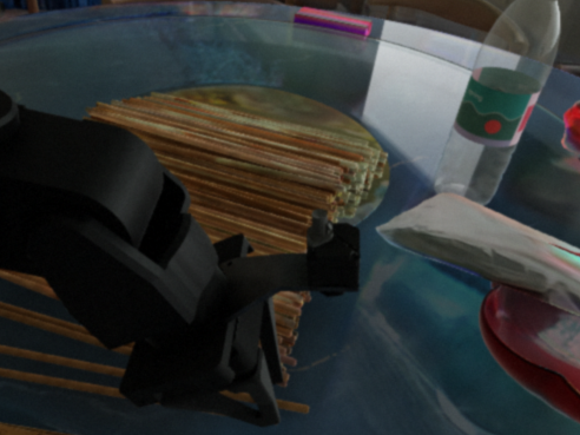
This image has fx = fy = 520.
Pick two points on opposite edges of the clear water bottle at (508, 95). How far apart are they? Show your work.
Real span ≈ 6.4 cm
Opposite edges: (468, 81), (533, 105)
Span in the image = √((533 - 468)² + (105 - 81)²) = 69 px
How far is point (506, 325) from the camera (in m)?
0.445
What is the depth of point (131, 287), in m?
0.237
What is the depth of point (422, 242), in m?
0.447
